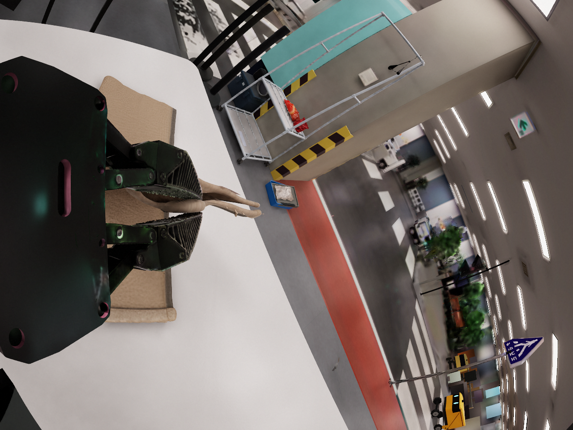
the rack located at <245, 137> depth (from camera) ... 81.3 in
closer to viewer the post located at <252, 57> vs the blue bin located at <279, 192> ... The post
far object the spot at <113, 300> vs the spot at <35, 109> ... The spot at <113, 300>
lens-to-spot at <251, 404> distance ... 13.6 in
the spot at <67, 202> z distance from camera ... 2.3 in
